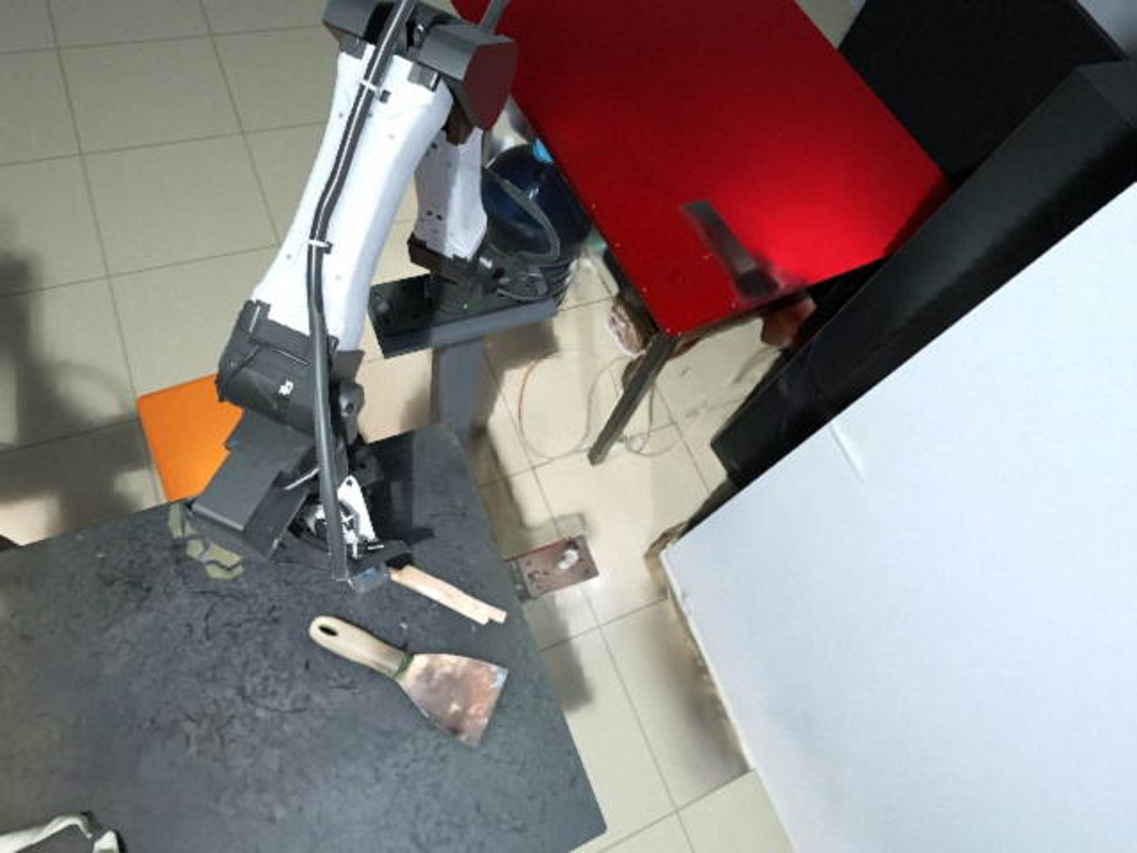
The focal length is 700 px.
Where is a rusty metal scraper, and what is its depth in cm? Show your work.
Pixel: (473, 692)
Endpoints: (311, 636), (492, 709)
Apparent span = sqrt((492 - 311)^2 + (709 - 636)^2) = 195 px
True span: about 18.7 cm
Depth = focal length * true span / apparent span = 700 * 18.7 / 195 = 67.1 cm
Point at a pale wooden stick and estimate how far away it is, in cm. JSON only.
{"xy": [462, 599], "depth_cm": 72.5}
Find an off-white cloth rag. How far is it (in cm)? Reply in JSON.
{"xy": [13, 841], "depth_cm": 56.9}
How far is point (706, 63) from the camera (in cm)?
152.7
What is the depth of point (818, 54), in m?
1.621
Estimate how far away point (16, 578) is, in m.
0.656
